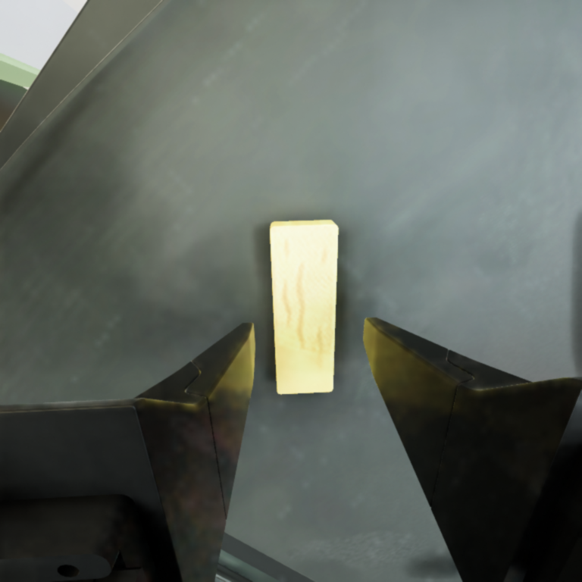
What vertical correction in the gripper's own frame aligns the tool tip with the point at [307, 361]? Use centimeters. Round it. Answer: Down by 2 cm.
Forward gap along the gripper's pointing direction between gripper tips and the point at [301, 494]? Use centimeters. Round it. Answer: Around 2 cm.
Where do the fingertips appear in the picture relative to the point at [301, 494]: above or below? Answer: Above.
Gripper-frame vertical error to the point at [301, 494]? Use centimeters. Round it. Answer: Down by 12 cm.
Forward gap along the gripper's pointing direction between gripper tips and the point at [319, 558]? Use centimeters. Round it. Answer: Around 2 cm.
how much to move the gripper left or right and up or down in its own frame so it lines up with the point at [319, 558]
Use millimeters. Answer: Right by 13 mm and down by 183 mm.
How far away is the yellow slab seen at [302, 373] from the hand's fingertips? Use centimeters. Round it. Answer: Around 3 cm.
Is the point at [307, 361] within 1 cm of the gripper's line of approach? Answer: No.
